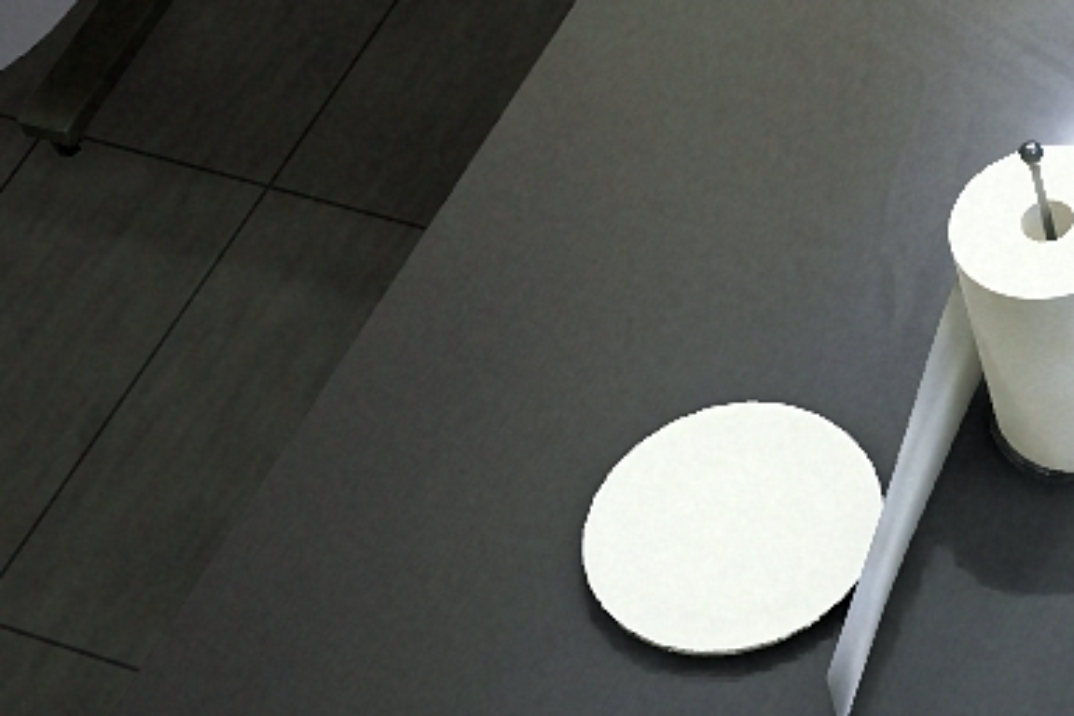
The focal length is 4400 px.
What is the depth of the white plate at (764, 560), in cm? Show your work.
True size ≈ 22.9 cm
Edges: (587, 575), (877, 478)
Apparent size = √((877 - 587)² + (575 - 478)²) = 306 px
Depth = focal length · true size / apparent size = 4400 · 22.9 / 306 = 329.3 cm
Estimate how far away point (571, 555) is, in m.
3.33
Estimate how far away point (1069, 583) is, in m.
3.24
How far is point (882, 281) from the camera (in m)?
3.46
